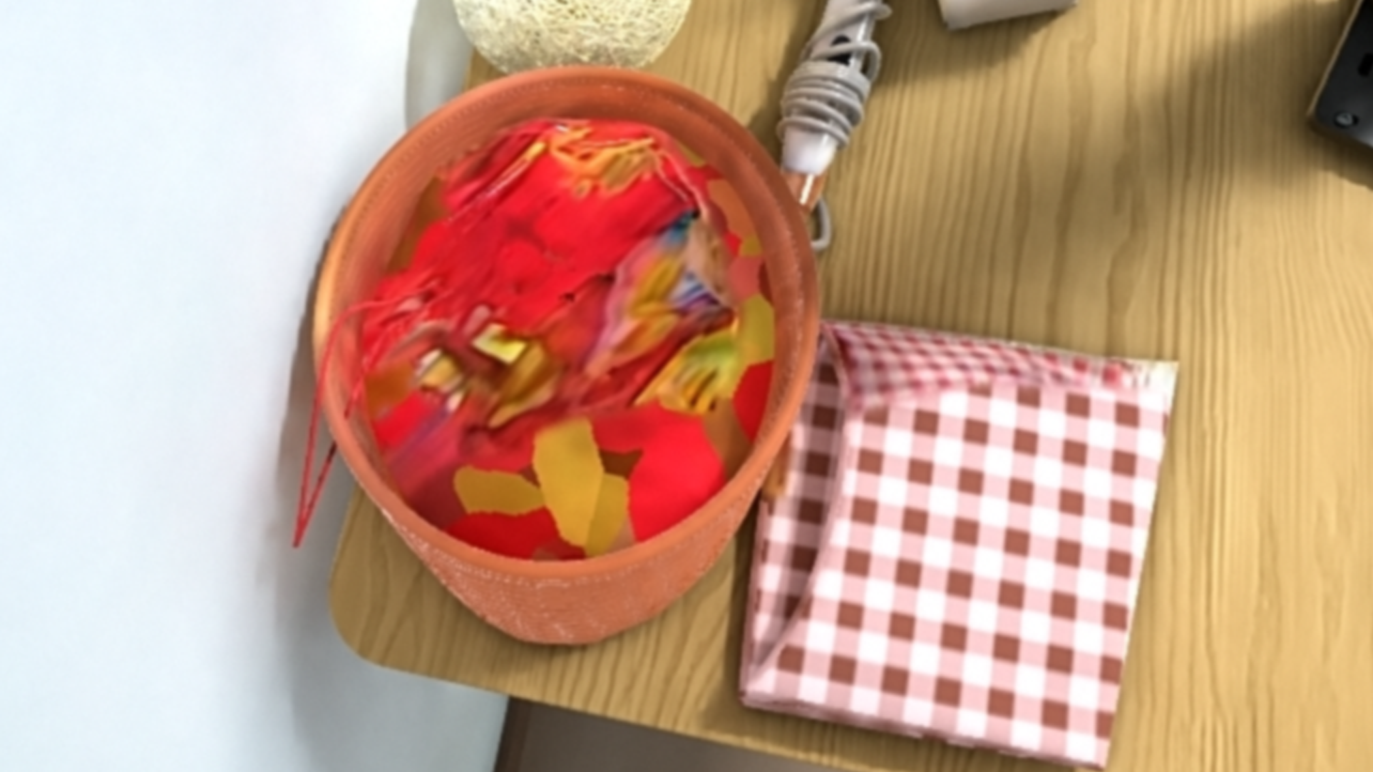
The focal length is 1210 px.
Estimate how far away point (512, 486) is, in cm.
57.3
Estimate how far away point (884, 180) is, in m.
0.675
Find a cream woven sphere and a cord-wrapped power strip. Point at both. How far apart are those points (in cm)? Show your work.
Cream woven sphere: at (668, 13), depth ≈ 63.2 cm
Cord-wrapped power strip: at (826, 80), depth ≈ 65.5 cm
Offset in the image plane ≈ 9.3 cm
Depth offset = 65.5 - 63.2 = 2.3 cm
Total distance = √(offset in the image plane² + depth offset²) = √(9.3² + 2.3²) = 9.6 cm
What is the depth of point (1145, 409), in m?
0.582
